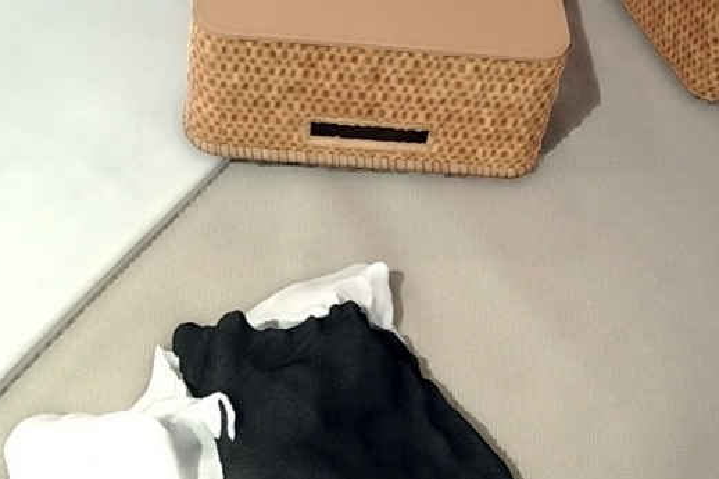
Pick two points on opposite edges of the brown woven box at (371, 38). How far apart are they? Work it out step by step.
Real span ≈ 26.8 cm
Endpoints: (190, 25), (567, 54)
Span in pixels = sqrt((567 - 190)^2 + (54 - 25)^2) = 378 px
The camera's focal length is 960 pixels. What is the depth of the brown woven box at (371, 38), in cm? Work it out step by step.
Depth = focal length * real span / span in pixels = 960 * 26.8 / 378 = 68.1 cm
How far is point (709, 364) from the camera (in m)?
0.719
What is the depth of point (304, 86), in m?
0.706
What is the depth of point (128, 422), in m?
0.539
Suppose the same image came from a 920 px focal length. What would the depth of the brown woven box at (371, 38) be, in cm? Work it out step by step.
Depth = focal length * real span / span in pixels = 920 * 26.8 / 378 = 65.2 cm
